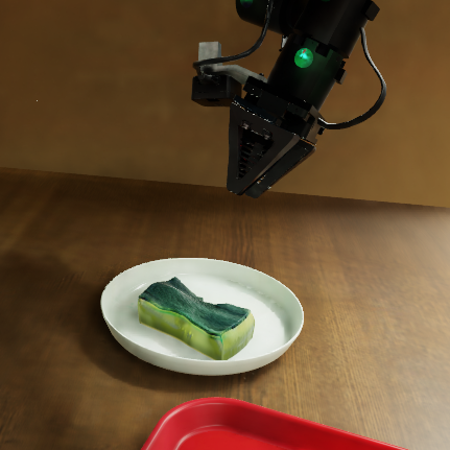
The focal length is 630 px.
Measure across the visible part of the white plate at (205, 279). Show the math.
Real span: about 18.2 cm
Edge pixels: (103, 316), (303, 316)
Apparent span = 303 - 103 = 200 px
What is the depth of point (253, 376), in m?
0.516
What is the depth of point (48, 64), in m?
0.881
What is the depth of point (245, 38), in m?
0.855
